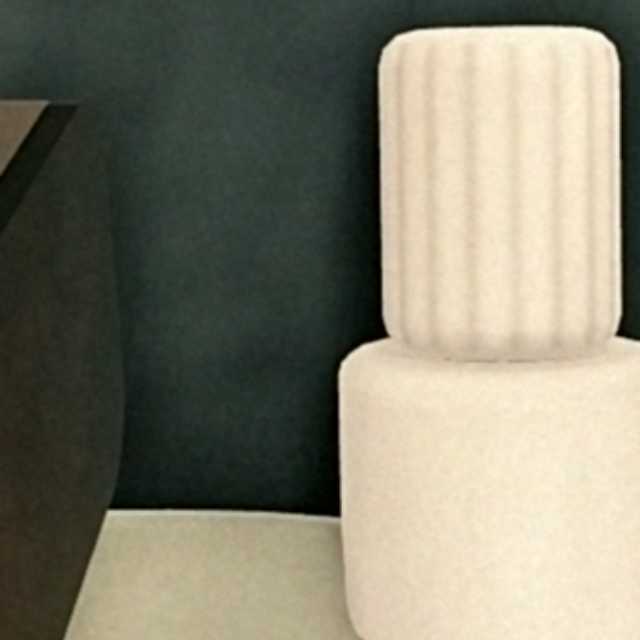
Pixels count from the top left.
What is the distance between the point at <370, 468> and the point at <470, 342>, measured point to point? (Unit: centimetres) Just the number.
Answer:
0.9
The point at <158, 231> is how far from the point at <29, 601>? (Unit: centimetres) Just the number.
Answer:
3.8
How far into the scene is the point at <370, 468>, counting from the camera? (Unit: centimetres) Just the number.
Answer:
9.2
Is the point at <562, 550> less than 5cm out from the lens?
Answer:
no
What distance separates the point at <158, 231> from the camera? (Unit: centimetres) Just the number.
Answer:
10.7
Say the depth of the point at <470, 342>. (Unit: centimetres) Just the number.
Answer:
9.0
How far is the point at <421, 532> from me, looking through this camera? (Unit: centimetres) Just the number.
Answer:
9.0
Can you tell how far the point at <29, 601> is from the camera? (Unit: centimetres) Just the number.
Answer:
7.3
